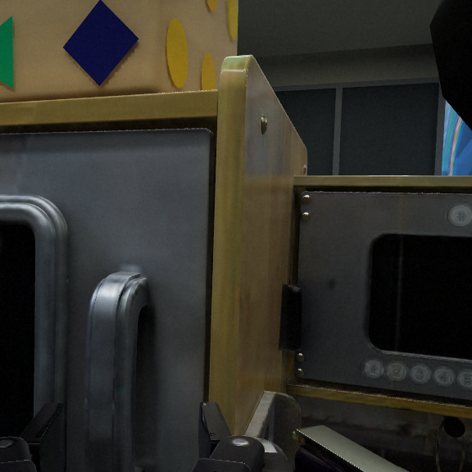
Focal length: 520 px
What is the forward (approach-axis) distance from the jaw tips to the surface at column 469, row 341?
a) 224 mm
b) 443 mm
a
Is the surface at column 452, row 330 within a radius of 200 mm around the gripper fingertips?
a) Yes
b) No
b
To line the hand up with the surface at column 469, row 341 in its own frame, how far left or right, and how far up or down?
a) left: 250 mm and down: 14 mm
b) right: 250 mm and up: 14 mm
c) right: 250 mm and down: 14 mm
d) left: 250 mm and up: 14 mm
c
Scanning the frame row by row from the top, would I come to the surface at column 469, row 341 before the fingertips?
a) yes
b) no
a
